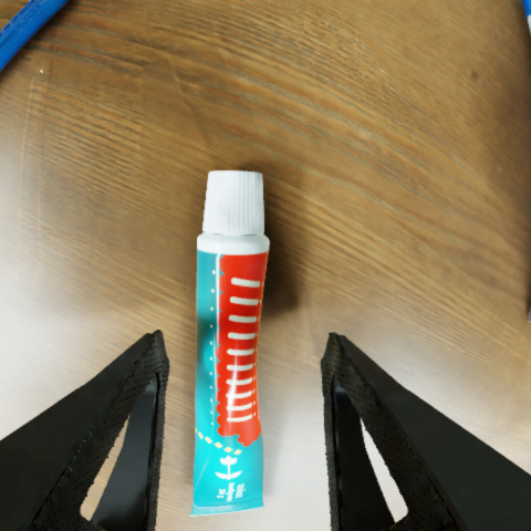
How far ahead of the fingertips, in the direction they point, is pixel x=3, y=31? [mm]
The approach depth from the fingertips to pixel x=3, y=31 is about 39 mm.
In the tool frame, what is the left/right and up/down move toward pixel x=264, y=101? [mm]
The sideways and vertical offset from the gripper's axis to pixel x=264, y=101 is 6 mm to the right and 66 mm up.
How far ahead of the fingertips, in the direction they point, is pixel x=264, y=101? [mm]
The approach depth from the fingertips to pixel x=264, y=101 is about 38 mm.
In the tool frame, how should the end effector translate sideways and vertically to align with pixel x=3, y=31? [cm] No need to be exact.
To center pixel x=3, y=31 on the tool axis, the gripper moves 9 cm to the left and 11 cm up.
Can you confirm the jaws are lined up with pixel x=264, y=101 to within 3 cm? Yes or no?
No
